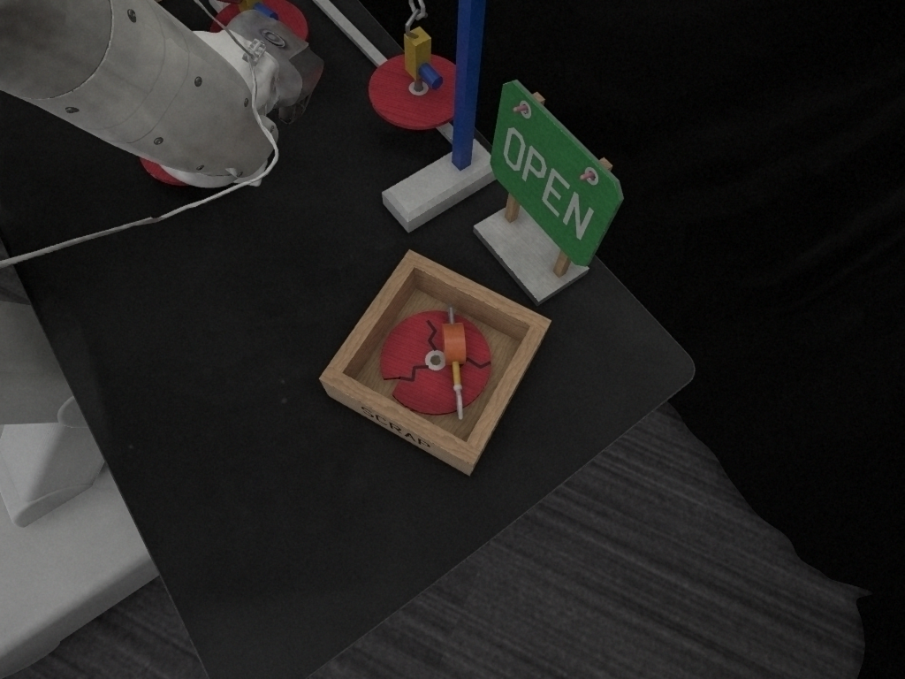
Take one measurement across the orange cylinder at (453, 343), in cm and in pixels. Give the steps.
Physical size ≈ 12.9 cm
Opposite edges: (451, 302), (459, 418)
Size in the image = √((459 - 451)² + (418 - 302)²) = 116 px
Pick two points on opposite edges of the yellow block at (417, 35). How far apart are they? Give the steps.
Physical size ≈ 8.0 cm
Opposite edges: (417, 8), (417, 79)
Size in the image = 79 - 8 = 71 px
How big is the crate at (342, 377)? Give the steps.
Physical size ≈ 18.4 cm
Opposite edges: (392, 431), (472, 281)
Size in the image = √((472 - 392)² + (431 - 281)²) = 170 px
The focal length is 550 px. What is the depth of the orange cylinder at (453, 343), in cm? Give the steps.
Depth = focal length × physical size / size in the image = 550 × 12.9 / 116 = 61.2 cm
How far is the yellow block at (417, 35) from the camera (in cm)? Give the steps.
Depth = focal length × physical size / size in the image = 550 × 8.0 / 71 = 62.0 cm
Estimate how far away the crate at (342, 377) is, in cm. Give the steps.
Depth = focal length × physical size / size in the image = 550 × 18.4 / 170 = 59.5 cm
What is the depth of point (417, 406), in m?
0.596
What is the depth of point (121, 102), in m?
0.295
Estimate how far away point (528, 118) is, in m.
0.532
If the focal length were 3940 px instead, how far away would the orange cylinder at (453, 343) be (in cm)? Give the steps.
Depth = focal length × physical size / size in the image = 3940 × 12.9 / 116 = 438.2 cm
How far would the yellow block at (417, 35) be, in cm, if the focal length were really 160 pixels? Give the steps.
Depth = focal length × physical size / size in the image = 160 × 8.0 / 71 = 18.0 cm
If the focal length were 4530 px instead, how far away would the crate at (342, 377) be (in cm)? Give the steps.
Depth = focal length × physical size / size in the image = 4530 × 18.4 / 170 = 490.3 cm
